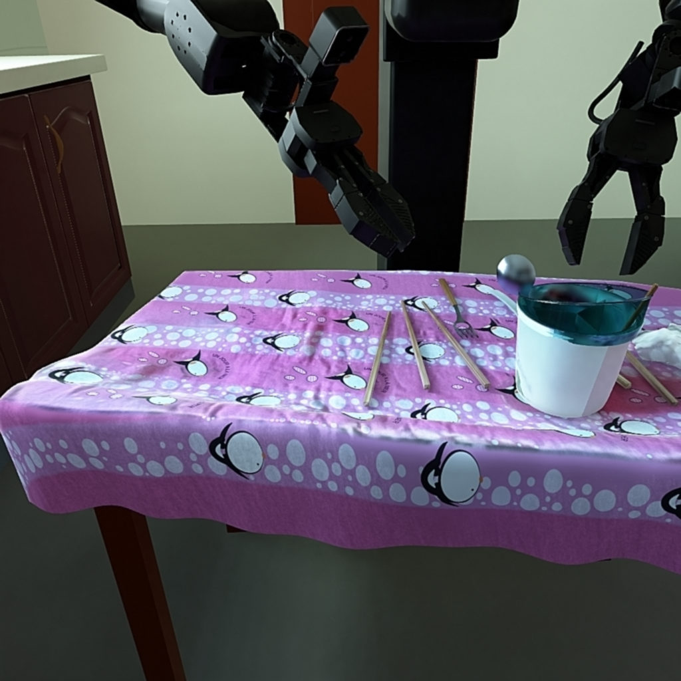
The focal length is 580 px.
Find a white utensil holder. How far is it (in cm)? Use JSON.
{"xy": [594, 344], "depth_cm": 56.1}
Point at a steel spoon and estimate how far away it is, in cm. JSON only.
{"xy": [517, 278], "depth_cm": 61.8}
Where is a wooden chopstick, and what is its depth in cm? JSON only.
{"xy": [453, 341], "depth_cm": 76.7}
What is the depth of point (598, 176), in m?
0.695
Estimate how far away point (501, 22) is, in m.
0.812
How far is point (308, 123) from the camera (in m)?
0.628
